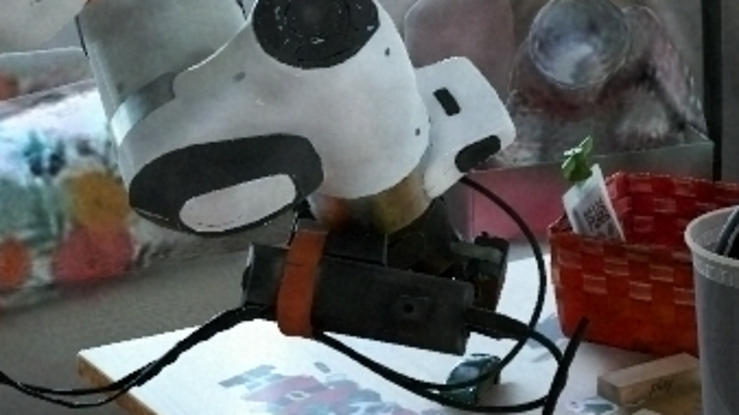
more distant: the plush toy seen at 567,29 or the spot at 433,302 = plush toy seen at 567,29
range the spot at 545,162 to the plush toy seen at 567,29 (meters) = 0.14
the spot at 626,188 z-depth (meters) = 2.62
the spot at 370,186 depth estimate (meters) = 2.17
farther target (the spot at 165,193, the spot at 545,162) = spot at 545,162
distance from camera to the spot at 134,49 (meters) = 2.14
